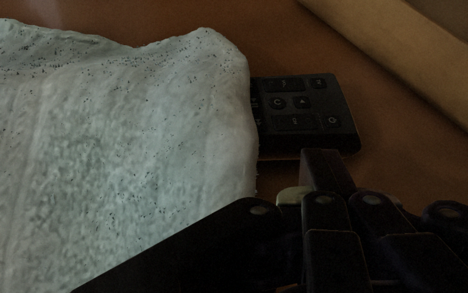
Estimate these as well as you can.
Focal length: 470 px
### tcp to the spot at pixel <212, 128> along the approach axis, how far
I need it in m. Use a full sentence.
Only counting the approach direction, the spot at pixel <212, 128> is forward of the fingertip plane by 0.025 metres.

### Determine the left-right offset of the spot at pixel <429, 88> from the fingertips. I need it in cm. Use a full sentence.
Centering the tool tip on the spot at pixel <429, 88> calls for a sideways translation of 8.1 centimetres right.

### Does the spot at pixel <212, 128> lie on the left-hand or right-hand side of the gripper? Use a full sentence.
Relative to the gripper, the spot at pixel <212, 128> is on the left.

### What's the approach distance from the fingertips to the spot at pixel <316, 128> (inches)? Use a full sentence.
Looking down the gripper's axis, the fingertips are behind the spot at pixel <316, 128> by 2.0 inches.

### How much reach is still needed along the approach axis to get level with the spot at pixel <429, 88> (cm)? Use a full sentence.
Along the gripper's pointing direction, the spot at pixel <429, 88> lies ahead of the fingertips by 10.9 centimetres.

